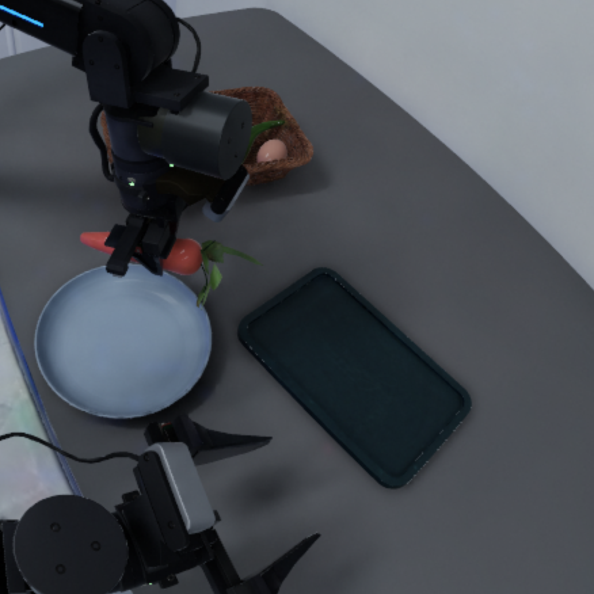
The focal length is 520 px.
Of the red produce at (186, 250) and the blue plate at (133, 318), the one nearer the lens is the red produce.
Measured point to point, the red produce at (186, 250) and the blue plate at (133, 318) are 138 mm apart.
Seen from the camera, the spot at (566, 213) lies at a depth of 761 mm.
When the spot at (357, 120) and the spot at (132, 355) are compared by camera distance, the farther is the spot at (357, 120).
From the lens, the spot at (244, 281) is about 657 mm away.
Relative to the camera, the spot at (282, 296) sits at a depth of 642 mm.
